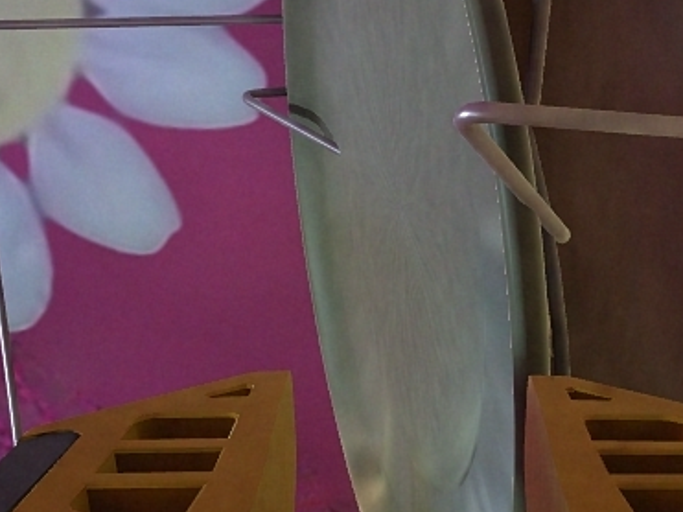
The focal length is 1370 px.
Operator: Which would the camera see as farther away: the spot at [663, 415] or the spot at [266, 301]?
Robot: spot at [266, 301]
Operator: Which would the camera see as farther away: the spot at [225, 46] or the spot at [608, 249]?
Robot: spot at [225, 46]
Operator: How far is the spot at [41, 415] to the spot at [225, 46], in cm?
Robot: 11.8
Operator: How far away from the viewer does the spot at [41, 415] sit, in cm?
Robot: 38.9
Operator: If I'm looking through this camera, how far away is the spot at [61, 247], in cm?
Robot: 36.6
